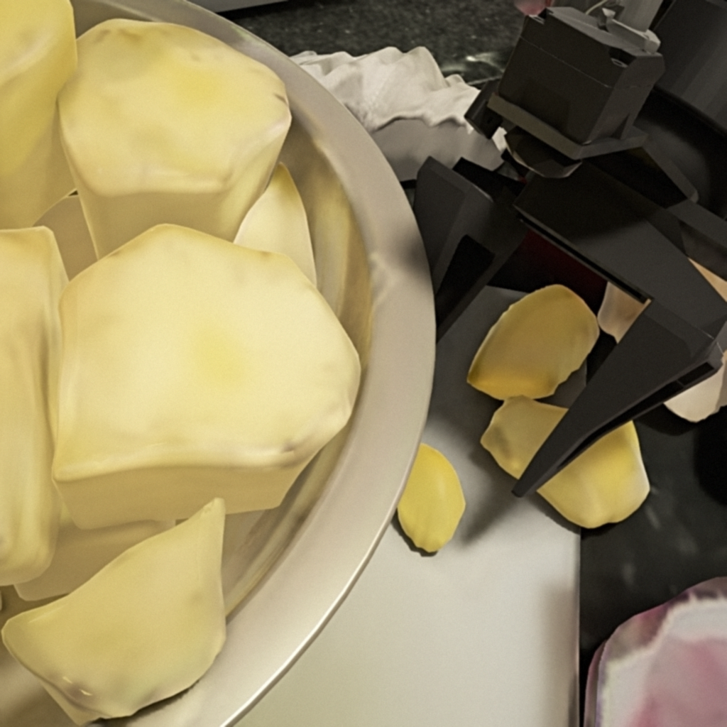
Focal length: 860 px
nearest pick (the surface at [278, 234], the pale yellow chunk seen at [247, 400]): pale yellow chunk seen at [247, 400]
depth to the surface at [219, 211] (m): 0.252
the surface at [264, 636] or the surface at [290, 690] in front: surface at [264, 636]
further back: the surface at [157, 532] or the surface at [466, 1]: surface at [466, 1]
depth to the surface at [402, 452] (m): 0.207
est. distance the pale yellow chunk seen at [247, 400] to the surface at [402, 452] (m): 0.039
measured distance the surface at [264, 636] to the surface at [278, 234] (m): 0.122
